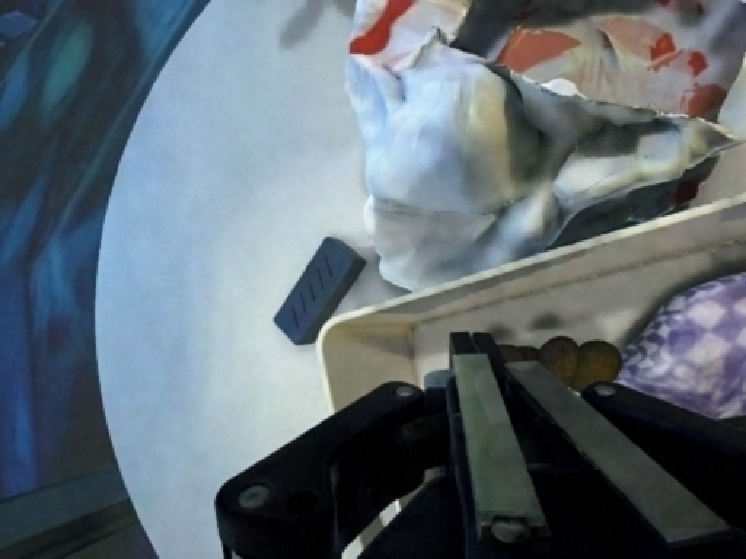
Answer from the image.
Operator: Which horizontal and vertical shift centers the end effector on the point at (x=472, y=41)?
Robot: right 0.057 meters, up 0.191 meters
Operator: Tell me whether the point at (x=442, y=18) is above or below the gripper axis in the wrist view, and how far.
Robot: up 0.173 meters
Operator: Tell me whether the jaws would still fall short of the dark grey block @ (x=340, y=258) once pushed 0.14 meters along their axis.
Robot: yes
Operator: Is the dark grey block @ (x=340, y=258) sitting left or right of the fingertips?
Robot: left
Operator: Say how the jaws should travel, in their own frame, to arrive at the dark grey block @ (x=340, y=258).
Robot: left 0.083 meters, down 0.035 meters, forward 0.328 meters
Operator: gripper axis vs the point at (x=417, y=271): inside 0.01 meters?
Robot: no
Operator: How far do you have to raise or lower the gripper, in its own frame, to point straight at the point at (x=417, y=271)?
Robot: down 0.032 meters
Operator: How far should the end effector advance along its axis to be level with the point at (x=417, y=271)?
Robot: 0.257 meters
